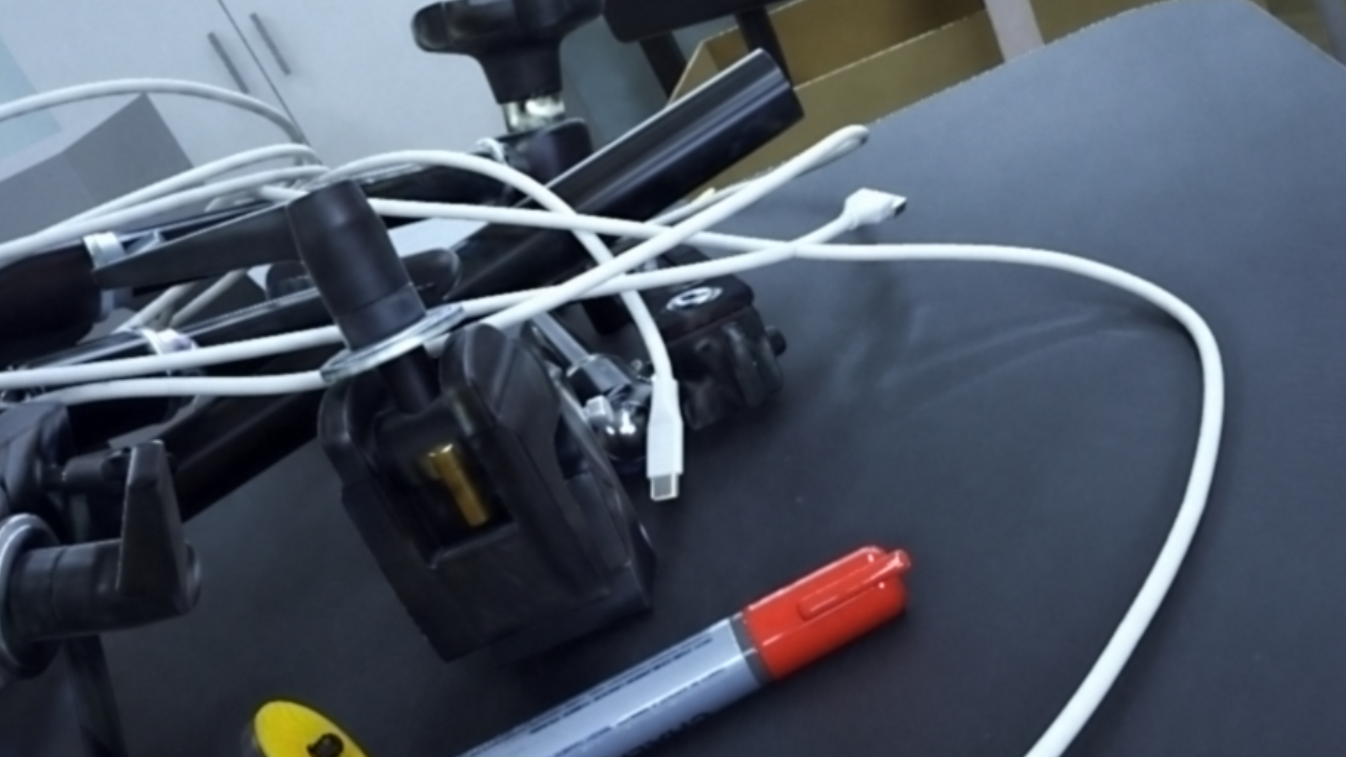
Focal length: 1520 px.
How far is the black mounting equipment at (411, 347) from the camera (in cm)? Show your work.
Actual size ~ 14.2 cm
Endpoints: (279, 203), (650, 607)
Apparent size = sqrt((650 - 279)**2 + (607 - 203)**2) = 549 px
Distance = focal length * actual size / apparent size = 1520 * 14.2 / 549 = 39.3 cm
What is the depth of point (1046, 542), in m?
0.36
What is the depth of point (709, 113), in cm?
48.4
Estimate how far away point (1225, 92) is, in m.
0.56
